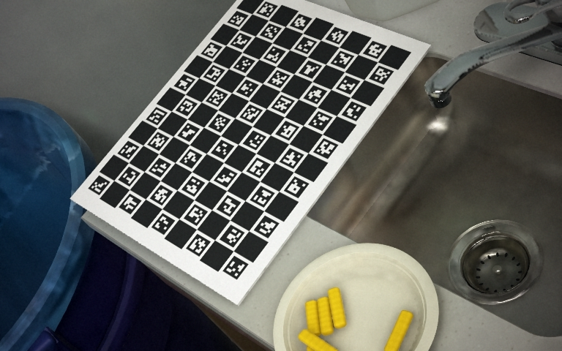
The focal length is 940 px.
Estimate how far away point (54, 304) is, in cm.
125.3
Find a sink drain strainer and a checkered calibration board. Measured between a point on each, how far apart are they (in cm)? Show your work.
Sink drain strainer: pixel (502, 273), depth: about 116.9 cm
Checkered calibration board: pixel (206, 137), depth: about 122.2 cm
Gap in the image plane: about 40.8 cm
Depth gap = 122.2 - 116.9 = 5.3 cm
Straight-line distance = sqrt(gap in the image plane^2 + depth gap^2) = sqrt(40.8^2 + 5.3^2) = 41.1 cm
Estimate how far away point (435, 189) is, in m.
1.241
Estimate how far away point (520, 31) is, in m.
1.117
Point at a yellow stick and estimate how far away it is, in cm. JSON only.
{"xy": [323, 317], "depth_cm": 100.4}
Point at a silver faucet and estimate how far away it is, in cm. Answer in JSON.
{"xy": [448, 79], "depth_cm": 94.4}
